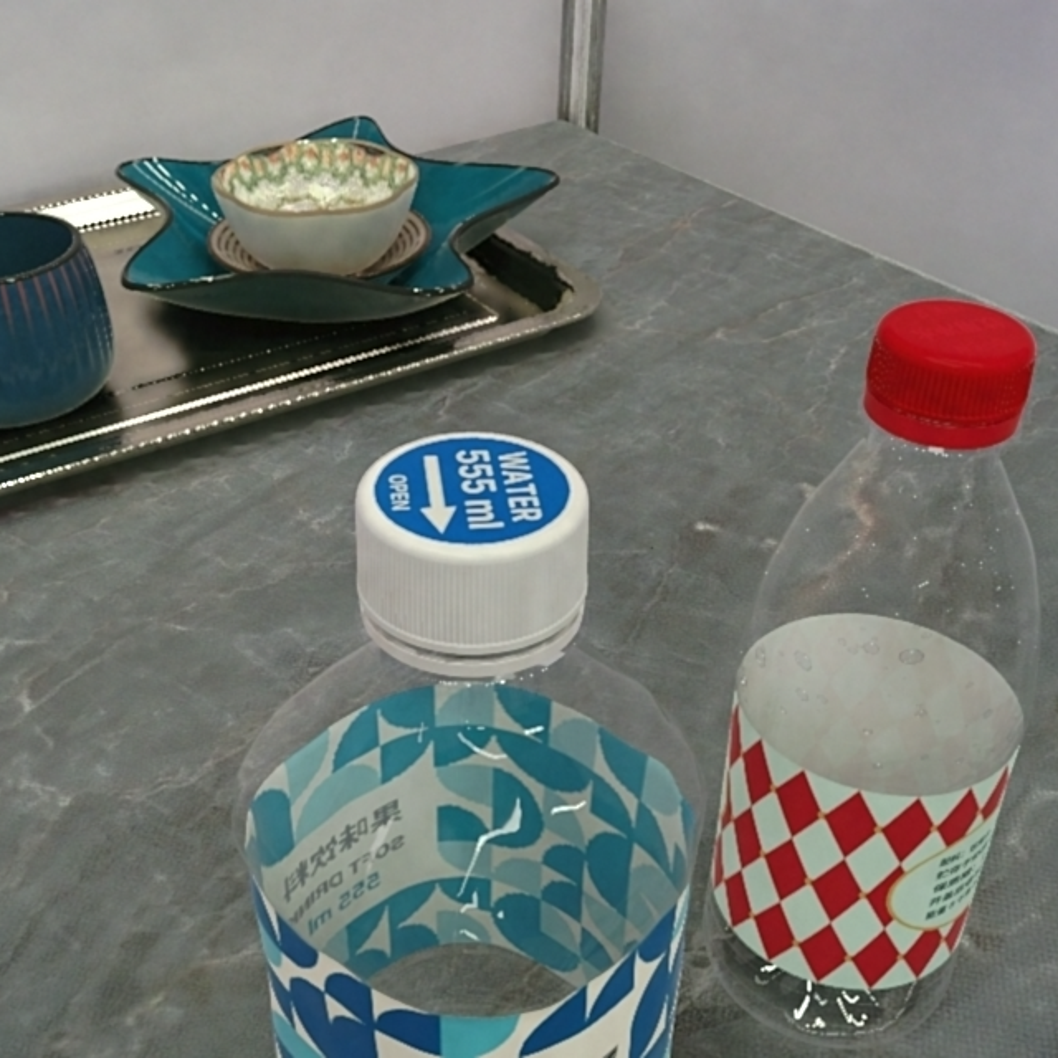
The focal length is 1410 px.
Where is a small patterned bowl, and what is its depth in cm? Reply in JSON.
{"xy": [334, 202], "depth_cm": 67.7}
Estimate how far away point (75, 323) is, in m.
0.545
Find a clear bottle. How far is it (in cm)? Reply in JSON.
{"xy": [901, 595], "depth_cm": 26.1}
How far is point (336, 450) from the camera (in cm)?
55.1
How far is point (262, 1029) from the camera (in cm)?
33.5
